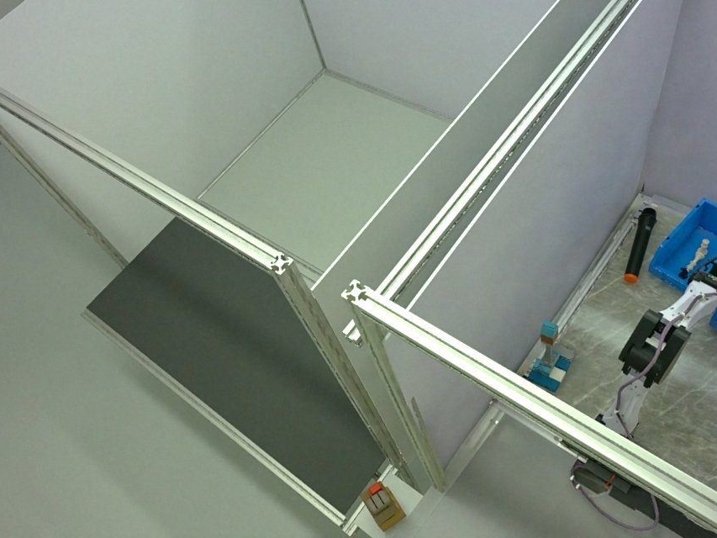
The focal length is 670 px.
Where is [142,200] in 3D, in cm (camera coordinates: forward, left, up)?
(229.9, 73.4, 23.3)

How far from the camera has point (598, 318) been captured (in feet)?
6.049

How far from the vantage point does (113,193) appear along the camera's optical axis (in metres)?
2.196

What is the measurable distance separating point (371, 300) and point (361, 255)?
0.750ft

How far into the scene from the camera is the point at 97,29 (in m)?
1.907

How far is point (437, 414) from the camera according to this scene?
4.605 feet

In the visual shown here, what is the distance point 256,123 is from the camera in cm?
256.4

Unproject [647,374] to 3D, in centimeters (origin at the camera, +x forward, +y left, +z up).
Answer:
(133.8, -57.7, -21.0)

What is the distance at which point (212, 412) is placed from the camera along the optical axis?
1.956 metres

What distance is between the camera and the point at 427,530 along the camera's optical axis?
1.641 metres

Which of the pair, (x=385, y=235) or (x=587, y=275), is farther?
(x=587, y=275)

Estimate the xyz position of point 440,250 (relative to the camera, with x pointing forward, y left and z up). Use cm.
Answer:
(135.9, -16.7, 3.8)

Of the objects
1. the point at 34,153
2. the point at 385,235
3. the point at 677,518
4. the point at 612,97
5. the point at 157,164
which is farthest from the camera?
the point at 157,164

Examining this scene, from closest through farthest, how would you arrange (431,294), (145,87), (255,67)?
(431,294) → (145,87) → (255,67)

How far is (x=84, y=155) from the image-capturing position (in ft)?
4.017

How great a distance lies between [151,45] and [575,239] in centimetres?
137.7

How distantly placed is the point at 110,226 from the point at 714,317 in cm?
183.0

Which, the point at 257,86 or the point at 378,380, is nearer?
the point at 378,380

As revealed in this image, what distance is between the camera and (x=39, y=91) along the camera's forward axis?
1.857 m

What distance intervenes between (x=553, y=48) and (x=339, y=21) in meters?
1.217

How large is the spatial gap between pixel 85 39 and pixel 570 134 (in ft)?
4.524

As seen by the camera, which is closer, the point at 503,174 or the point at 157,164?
the point at 503,174

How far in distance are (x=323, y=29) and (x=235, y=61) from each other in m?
0.370
